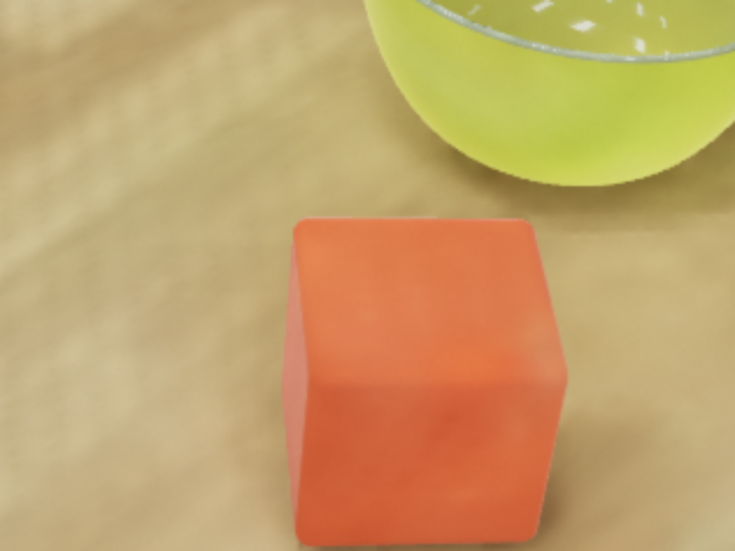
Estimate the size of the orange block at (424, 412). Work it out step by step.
True size ≈ 6.8 cm
Edge pixels: (424, 219), (424, 544)
Size in pixels = 544 - 219 = 325 px
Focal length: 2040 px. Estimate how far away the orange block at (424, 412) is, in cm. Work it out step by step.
Depth = focal length × true size / size in pixels = 2040 × 6.8 / 325 = 42.7 cm
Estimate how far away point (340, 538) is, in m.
0.425
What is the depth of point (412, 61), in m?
0.496
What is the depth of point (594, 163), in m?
0.502
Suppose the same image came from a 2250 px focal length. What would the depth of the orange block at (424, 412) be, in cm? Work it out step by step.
Depth = focal length × true size / size in pixels = 2250 × 6.8 / 325 = 47.1 cm
